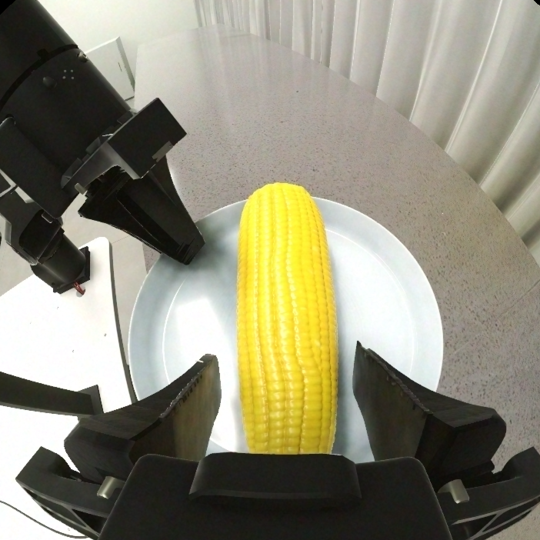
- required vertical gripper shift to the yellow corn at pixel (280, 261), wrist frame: 1.7 inches up
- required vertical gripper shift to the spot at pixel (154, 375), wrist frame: 0.7 inches down
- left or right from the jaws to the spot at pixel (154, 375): left
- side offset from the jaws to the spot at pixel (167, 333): 2.7 inches left
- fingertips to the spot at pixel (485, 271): 13.9 inches
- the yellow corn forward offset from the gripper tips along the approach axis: 0.4 inches
